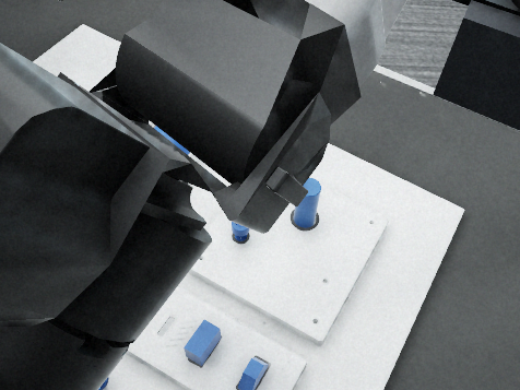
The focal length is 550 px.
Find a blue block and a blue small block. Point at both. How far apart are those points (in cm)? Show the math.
Blue block: pixel (198, 353), depth ≈ 32.6 cm
Blue small block: pixel (250, 379), depth ≈ 32.3 cm
Gap across the image ≈ 3.5 cm
Depth gap = 32.6 − 32.3 = 0.3 cm
Total distance = √(gap across the image² + depth gap²) = √(3.5² + 0.3²) = 3.5 cm
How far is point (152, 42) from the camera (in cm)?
19.4
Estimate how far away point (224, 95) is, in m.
0.183
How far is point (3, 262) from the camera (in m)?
0.124
